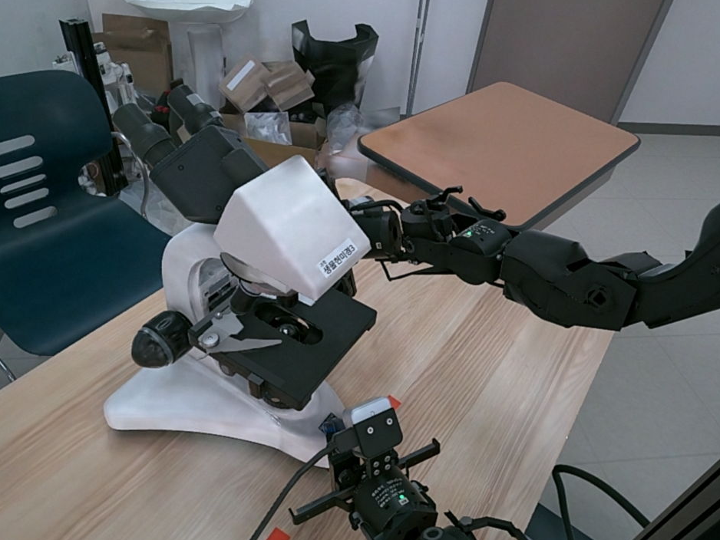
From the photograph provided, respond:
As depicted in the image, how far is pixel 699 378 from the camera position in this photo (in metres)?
1.725

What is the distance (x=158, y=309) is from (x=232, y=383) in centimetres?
23.8

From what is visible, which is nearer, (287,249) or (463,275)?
(287,249)

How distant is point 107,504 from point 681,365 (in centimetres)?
183.5

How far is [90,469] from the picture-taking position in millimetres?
572

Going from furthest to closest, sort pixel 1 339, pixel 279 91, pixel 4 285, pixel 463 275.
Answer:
1. pixel 279 91
2. pixel 1 339
3. pixel 4 285
4. pixel 463 275

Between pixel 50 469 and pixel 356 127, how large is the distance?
194.2cm

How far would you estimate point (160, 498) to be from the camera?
55.6 cm

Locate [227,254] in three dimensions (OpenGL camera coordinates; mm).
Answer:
(-118, 14, -450)

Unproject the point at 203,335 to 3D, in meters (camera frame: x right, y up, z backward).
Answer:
(-0.154, -0.064, -0.497)

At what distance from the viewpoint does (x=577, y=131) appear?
1.349m

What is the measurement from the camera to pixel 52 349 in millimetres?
1050

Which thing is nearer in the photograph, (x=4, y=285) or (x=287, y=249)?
(x=287, y=249)

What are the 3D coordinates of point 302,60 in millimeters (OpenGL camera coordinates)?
(-276, 994, -2414)

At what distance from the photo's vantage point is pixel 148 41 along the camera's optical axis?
215.0 centimetres

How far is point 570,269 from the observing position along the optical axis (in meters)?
0.487

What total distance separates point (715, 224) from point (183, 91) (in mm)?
452

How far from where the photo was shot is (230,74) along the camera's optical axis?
214.1 centimetres

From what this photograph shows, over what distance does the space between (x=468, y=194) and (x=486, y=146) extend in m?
0.228

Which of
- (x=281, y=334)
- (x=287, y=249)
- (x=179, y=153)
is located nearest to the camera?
(x=287, y=249)

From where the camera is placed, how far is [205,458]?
0.595 meters

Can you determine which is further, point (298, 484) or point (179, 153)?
point (298, 484)

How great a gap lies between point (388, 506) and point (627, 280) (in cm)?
27.6
